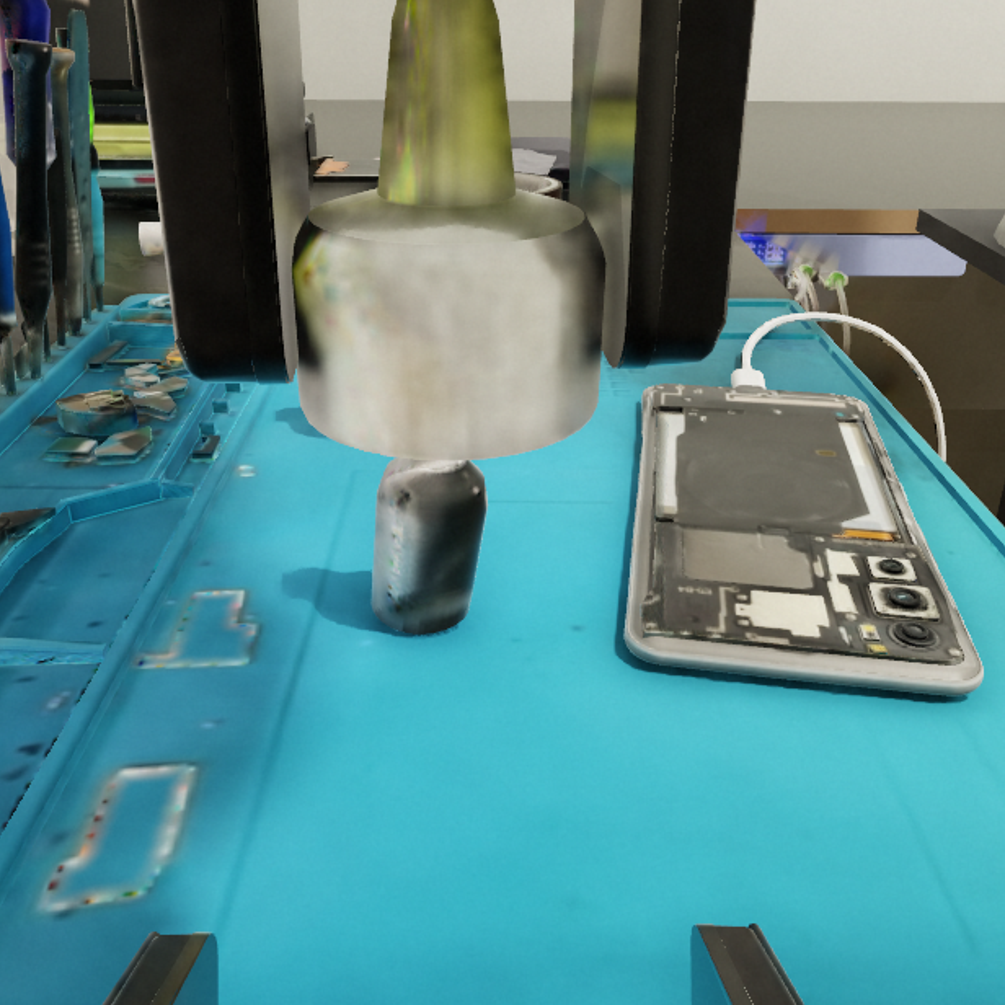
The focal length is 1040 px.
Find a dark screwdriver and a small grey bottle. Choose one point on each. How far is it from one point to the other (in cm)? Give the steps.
Dark screwdriver: at (38, 54), depth ≈ 30.9 cm
Small grey bottle: at (446, 506), depth ≈ 21.7 cm
Gap in the image plane ≈ 18.0 cm
Depth gap = 30.9 - 21.7 = 9.2 cm
Straight-line distance = √(gap in the image plane² + depth gap²) = √(18.0² + 9.2²) = 20.2 cm
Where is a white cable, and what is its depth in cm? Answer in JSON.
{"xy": [920, 376], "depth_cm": 43.3}
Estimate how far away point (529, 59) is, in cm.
121.1
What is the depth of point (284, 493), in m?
0.297
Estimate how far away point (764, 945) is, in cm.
10.2
